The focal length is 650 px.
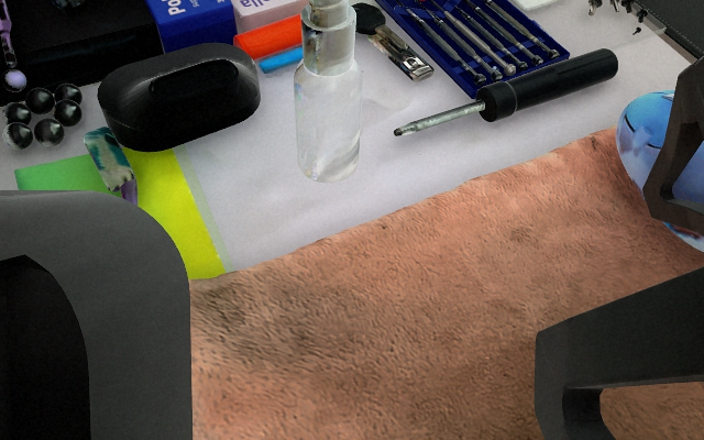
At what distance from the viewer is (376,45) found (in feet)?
1.209

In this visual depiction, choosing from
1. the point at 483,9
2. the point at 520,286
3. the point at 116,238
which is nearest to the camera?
the point at 116,238

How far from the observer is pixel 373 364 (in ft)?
0.799

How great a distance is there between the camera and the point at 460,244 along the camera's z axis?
0.280m

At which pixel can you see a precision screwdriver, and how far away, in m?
[494, 24], 0.378 m

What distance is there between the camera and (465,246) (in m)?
0.280

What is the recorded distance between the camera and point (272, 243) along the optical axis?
0.942ft

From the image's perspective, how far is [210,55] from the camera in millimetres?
328

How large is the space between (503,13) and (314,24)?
7.04 inches

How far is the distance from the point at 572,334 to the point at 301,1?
0.315 m

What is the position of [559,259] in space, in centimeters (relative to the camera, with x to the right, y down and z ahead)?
(9.0, 1.7, 28.0)

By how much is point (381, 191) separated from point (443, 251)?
4.7 cm

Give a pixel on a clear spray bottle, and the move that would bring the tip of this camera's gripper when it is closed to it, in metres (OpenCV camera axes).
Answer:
(322, 108), offset (0.001, -0.073, 0.156)

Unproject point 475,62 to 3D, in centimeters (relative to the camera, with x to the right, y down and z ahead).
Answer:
(6.9, -8.8, 35.9)

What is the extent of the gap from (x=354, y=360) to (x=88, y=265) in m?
0.225

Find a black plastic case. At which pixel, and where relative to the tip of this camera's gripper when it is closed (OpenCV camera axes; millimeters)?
(195, 107), offset (-56, -76, 171)

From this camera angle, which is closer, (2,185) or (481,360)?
(481,360)

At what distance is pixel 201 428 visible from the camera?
0.739 ft

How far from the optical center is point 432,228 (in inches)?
11.20

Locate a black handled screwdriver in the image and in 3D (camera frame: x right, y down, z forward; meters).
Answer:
(528, 96), at (0.090, -0.063, 0.330)

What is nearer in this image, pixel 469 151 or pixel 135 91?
pixel 135 91
